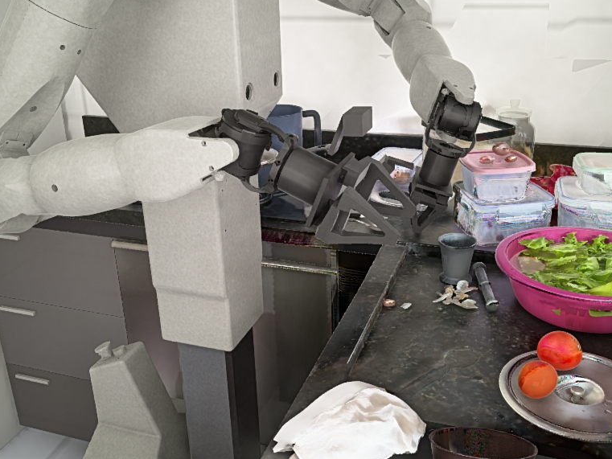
depth margin the grey container at pixel (458, 264) over the white cloth at pixel (355, 428):
0.428 meters
depth margin pixel (289, 362) over the red tomato at pixel (553, 346):
0.664 meters
pixel (269, 433) depth (from camera):
1.795 meters
pixel (323, 173) depth:
0.769 meters
